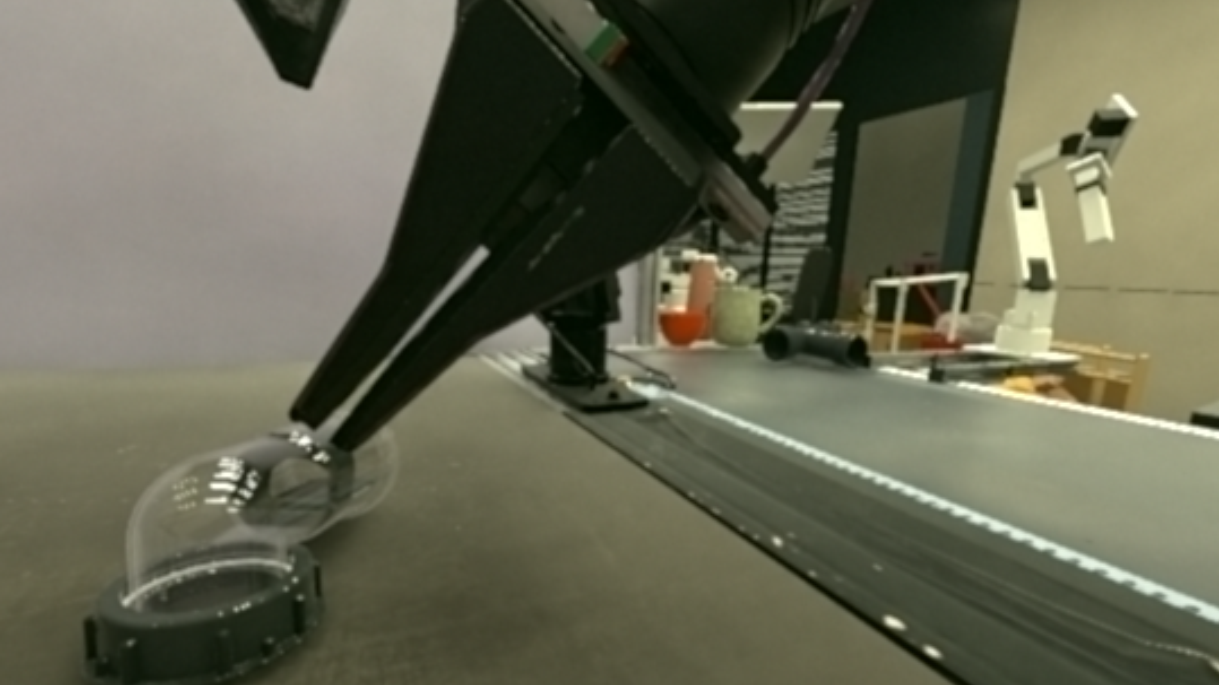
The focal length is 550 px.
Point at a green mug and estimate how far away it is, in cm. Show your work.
Location: (727, 315)
Edges: (710, 317), (777, 317)
Size in pixels = 777 − 710 = 67 px
True size ≈ 12.0 cm
Distance = focal length × true size ÷ size in pixels = 550 × 12.0 ÷ 67 = 98.5 cm
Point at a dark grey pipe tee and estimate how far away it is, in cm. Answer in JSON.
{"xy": [813, 337], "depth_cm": 84.5}
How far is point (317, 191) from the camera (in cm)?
73.8
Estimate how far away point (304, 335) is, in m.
0.76
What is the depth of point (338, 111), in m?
0.73
